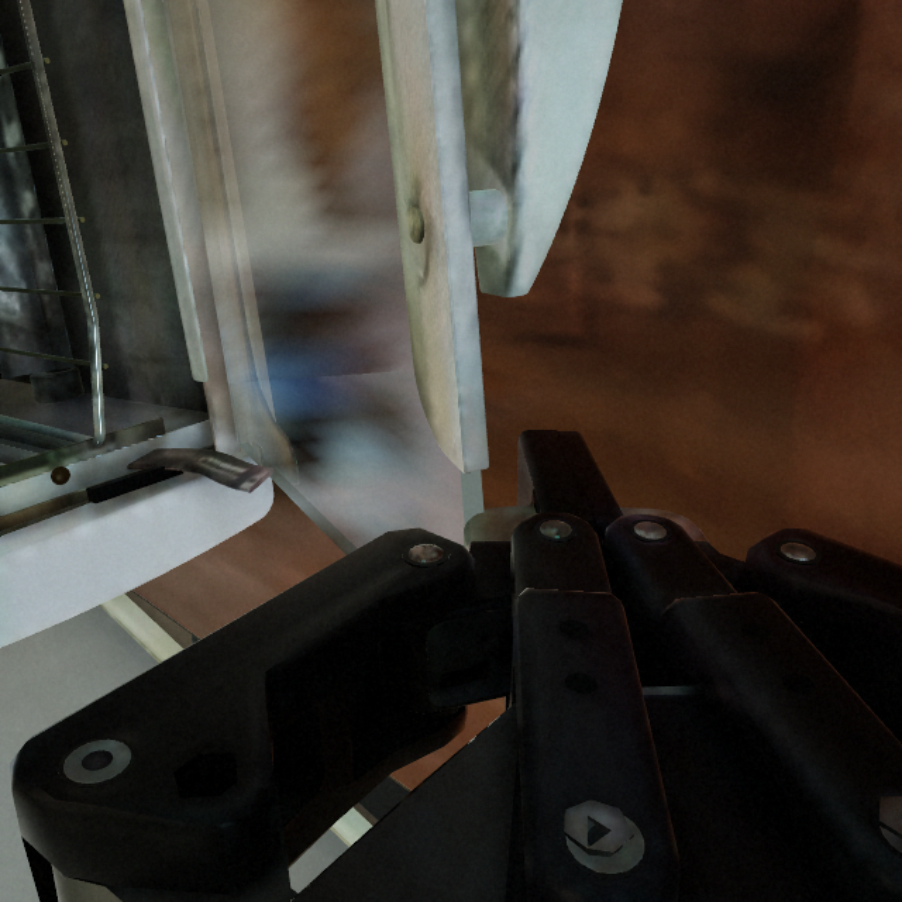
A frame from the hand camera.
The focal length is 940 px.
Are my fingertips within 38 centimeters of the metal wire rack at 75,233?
Yep

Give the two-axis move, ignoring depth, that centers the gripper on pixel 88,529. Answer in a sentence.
Move the gripper 11.2 centimeters to the left and 4.9 centimeters down.

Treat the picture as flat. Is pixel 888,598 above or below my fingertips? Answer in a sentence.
Pixel 888,598 appears below the fingertips in the picture.

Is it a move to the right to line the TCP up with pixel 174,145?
Nope

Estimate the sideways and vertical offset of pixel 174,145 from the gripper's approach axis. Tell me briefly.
Move 8.9 centimeters to the left and 4.7 centimeters up.

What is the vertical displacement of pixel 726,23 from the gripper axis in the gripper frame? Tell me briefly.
Move 7.8 centimeters up.

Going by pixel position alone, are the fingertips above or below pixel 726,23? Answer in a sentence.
The fingertips appear below pixel 726,23 in the image.

